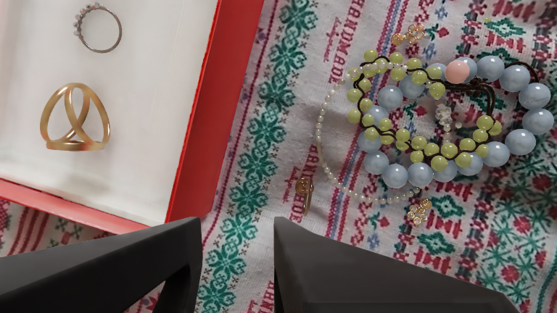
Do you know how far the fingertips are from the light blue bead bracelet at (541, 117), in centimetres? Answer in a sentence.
The light blue bead bracelet at (541, 117) is 13.8 cm away.
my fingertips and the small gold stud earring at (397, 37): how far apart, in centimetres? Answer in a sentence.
It measures 12.0 cm.
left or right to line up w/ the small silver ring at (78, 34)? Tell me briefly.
Left, judging by the image.
